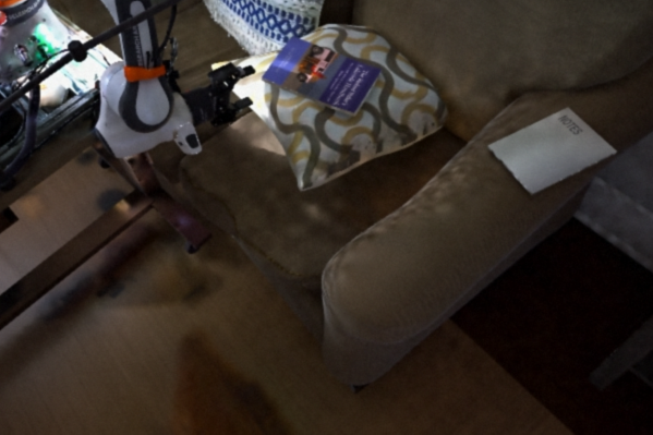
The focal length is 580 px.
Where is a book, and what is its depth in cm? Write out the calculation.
Location: (306, 74)
Edges: (274, 58), (368, 93)
Size in pixels = √((368 - 274)² + (93 - 58)²) = 100 px
Physical size ≈ 23.7 cm
Depth = focal length × physical size / size in pixels = 580 × 23.7 / 100 = 137.5 cm
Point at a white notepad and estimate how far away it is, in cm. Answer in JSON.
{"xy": [576, 143], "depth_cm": 109.6}
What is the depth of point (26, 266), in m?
1.996
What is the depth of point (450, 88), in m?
1.376
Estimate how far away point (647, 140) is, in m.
1.476
